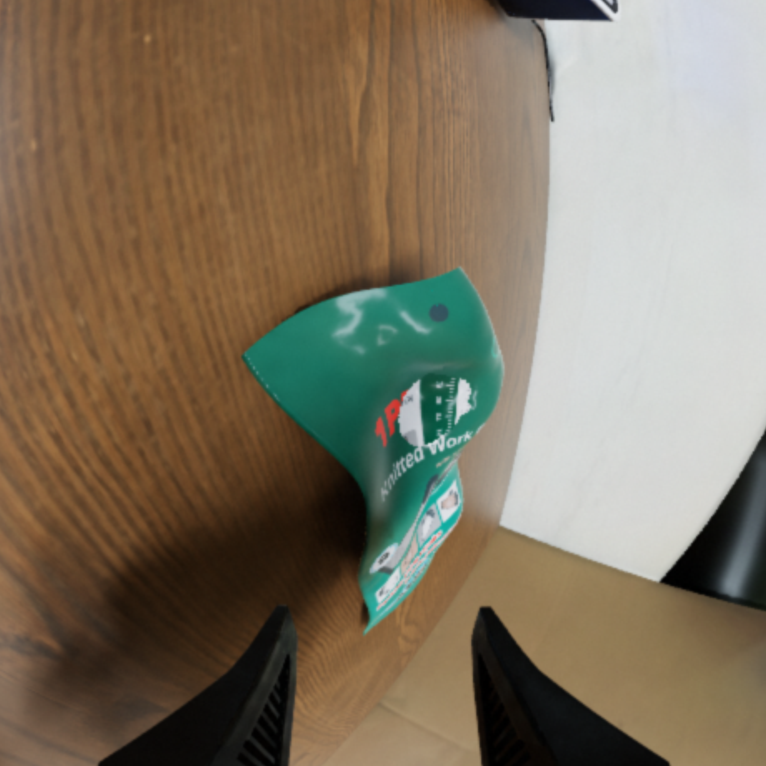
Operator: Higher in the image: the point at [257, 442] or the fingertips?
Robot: The point at [257, 442].
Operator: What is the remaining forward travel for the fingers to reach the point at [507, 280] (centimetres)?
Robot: About 26.1 centimetres.
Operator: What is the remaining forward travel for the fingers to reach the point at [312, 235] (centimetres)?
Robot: About 6.3 centimetres.
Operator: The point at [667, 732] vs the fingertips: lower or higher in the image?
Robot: Lower.
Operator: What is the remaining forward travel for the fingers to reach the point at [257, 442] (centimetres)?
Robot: About 4.5 centimetres.
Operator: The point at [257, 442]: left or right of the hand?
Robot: Left.
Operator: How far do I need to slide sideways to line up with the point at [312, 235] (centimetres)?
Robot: Left by 2.6 centimetres.
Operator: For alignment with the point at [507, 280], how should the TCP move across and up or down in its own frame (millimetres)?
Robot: Right by 108 millimetres and up by 90 millimetres.
